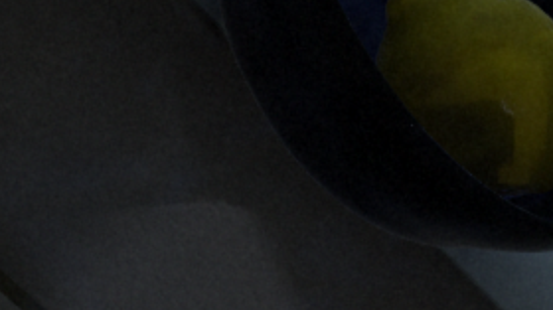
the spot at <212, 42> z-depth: 19.7 in.
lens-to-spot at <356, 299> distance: 23.1 in.
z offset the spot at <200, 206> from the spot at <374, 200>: 4.2 in.
